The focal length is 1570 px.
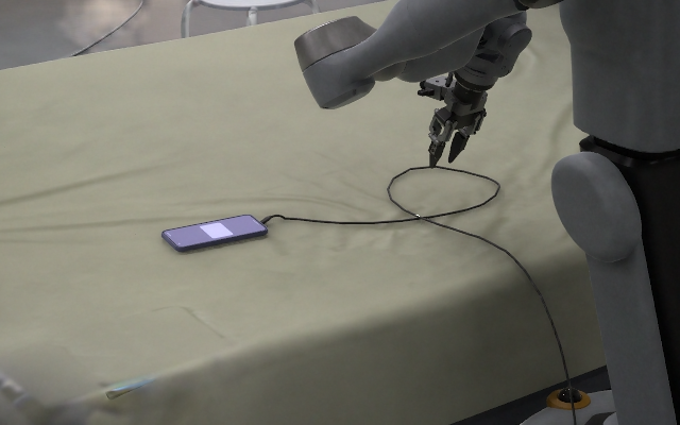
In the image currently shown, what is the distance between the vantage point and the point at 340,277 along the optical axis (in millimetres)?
2491

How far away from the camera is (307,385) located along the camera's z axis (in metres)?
2.32

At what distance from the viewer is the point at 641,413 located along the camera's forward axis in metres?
2.24

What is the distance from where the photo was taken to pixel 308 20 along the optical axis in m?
3.91

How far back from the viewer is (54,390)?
214.3 centimetres

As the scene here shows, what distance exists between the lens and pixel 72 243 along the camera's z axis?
2612 mm

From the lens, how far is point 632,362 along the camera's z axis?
87.91 inches

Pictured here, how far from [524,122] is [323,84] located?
106.2 cm

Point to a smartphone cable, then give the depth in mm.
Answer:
(426, 218), 2702 mm

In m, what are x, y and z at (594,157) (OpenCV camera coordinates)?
(0.356, -0.077, 2.194)

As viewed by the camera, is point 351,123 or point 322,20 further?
point 322,20

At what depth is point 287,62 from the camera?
11.714 ft

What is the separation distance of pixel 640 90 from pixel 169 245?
0.87 m

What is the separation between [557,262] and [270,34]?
1.43m

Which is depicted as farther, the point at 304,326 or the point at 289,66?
the point at 289,66

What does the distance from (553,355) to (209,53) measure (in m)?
1.36

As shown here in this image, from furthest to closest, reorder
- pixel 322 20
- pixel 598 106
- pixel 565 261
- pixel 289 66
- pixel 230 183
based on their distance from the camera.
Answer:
pixel 322 20 > pixel 289 66 > pixel 230 183 > pixel 565 261 > pixel 598 106

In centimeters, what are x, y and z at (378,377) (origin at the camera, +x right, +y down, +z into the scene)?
(5.9, 25.3, 239.9)
